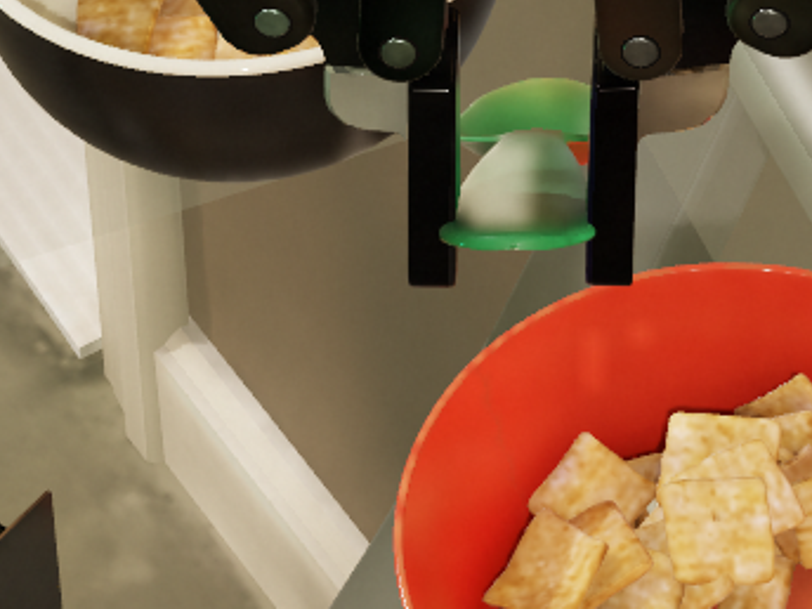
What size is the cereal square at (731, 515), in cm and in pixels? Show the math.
Actual size ≈ 3.0 cm
Endpoints: (731, 415), (731, 580)
Size in the image = 580 − 415 = 165 px
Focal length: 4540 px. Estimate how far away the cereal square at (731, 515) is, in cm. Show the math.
Distance = focal length × actual size ÷ size in the image = 4540 × 3.0 ÷ 165 = 82.5 cm
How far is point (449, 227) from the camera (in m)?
0.650
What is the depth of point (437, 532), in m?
0.801
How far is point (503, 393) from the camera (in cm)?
81.5
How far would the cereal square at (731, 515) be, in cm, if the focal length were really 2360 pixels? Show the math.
Distance = focal length × actual size ÷ size in the image = 2360 × 3.0 ÷ 165 = 42.9 cm
